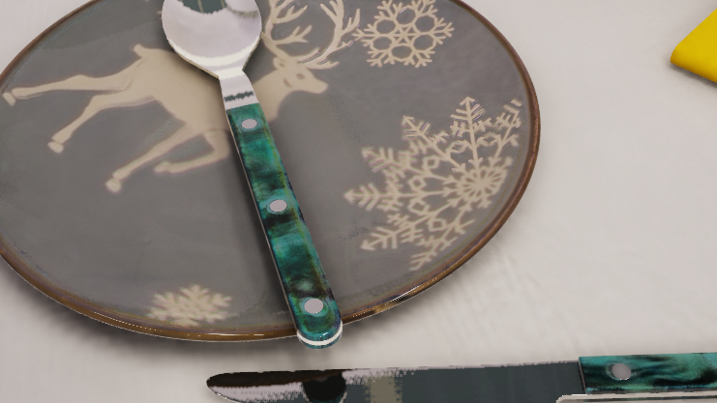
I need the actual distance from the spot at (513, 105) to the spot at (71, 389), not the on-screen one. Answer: 19.1 cm
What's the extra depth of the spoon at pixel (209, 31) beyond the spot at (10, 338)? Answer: 10.0 cm
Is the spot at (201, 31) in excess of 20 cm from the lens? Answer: yes
